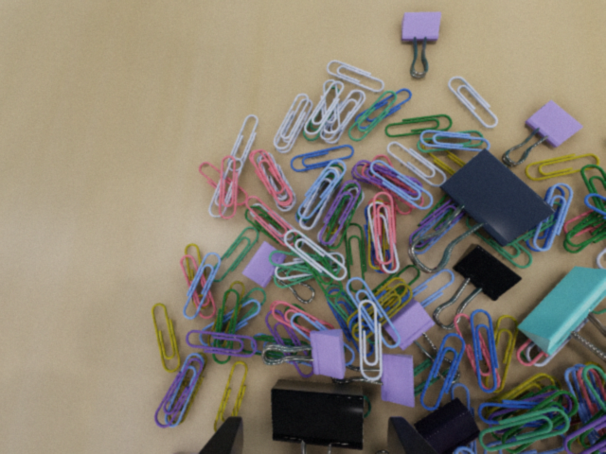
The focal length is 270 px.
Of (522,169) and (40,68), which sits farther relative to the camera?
(40,68)

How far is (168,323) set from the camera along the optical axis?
11.5 cm

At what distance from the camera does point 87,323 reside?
120 millimetres

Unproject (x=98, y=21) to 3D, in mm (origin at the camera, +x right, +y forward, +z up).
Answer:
(-110, 147, 111)

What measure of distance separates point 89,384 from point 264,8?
193 mm

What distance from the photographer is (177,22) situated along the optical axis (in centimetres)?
14.3

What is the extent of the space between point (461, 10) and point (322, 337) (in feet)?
0.523

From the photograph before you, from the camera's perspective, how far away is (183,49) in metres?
0.139

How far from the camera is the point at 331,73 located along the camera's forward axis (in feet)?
0.417

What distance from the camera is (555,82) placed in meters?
0.119

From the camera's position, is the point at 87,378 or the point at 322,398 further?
the point at 87,378

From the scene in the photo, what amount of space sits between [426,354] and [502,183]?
0.068 metres

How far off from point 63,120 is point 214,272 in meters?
0.115

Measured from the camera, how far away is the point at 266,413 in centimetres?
10.8

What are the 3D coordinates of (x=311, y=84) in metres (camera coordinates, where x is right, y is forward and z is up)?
(0.004, 0.130, 0.067)

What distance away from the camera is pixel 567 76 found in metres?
0.119
